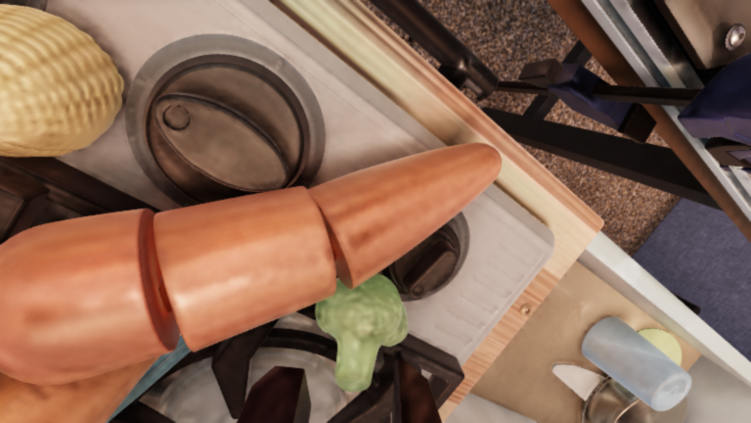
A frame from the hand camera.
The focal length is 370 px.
What is the depth value of the white utensil at <575, 378> (centimeters)? Answer: Roughly 35.2 cm.
What's the horizontal offset of the black cylindrical bar at <454, 61> from the tool tip in this view (centimeters)? Answer: For the black cylindrical bar at <454, 61>: 4.7 cm to the right.
How far does the camera sit from the point at <655, 97> (centimeters)? Answer: About 16.4 cm.
